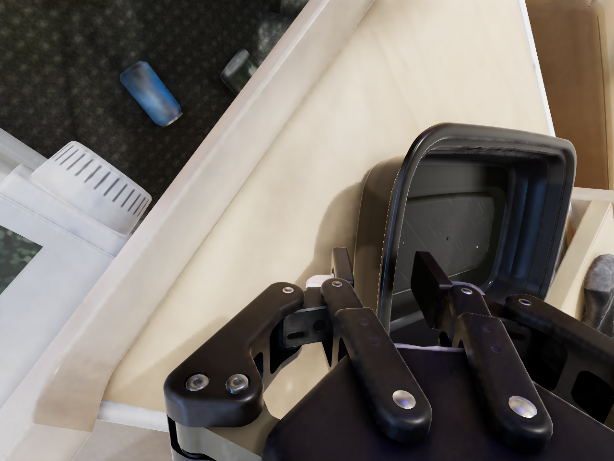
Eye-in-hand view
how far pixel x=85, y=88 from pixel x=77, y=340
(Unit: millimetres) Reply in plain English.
It's about 724 millimeters.

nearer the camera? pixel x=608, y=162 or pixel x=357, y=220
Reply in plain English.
Pixel x=357, y=220 is nearer the lens.

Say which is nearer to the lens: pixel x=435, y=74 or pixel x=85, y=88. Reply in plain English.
Pixel x=435, y=74, by the look of it.

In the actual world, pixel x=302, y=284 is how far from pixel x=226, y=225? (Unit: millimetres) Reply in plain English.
56 millimeters or so.

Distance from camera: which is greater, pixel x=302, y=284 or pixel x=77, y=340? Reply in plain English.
Pixel x=302, y=284 is deeper.

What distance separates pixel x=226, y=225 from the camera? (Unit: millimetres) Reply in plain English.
Maybe 143 millimeters.

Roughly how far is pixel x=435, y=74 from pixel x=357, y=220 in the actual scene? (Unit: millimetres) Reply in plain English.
About 103 millimeters.

